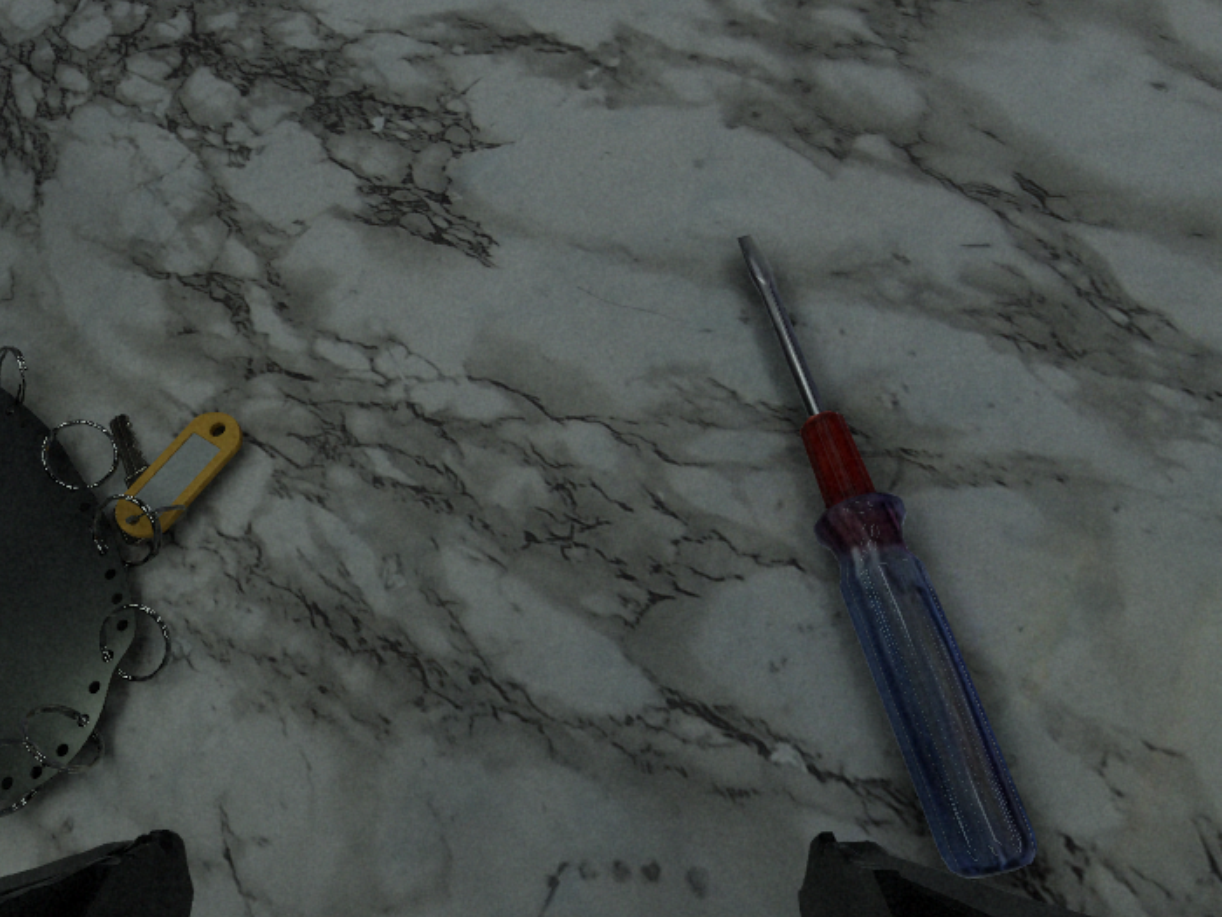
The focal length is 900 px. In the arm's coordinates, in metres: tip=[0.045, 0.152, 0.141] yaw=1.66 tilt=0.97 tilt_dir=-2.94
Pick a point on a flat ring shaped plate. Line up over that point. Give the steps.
Flat ring shaped plate: at (6, 481)
Spot straight below the gripper: (602, 872)
Offset right in the picture ≈ -0.200 m
Offset up in the picture ≈ 0.125 m
Picture right, in the arm's axes = (cos(yaw), sin(yaw)) = (cos(1.66), sin(1.66)) = (-0.089, 0.996)
Picture up, in the arm's axes = (-sin(yaw), cos(yaw)) = (-0.996, -0.089)
Move = offset right * picture right + offset up * picture up = -0.200 * (-0.089, 0.996) + 0.125 * (-0.996, -0.089) = (-0.107, -0.210) m
Goal = tip + move = (0.045, 0.152) + (-0.107, -0.210) = (-0.062, -0.058) m
Length of the move = sqrt((-0.107)^2 + (-0.210)^2) = 0.236 m
Lined up before moving (within 0.02 m)? 0.236 >= 0.02, so no
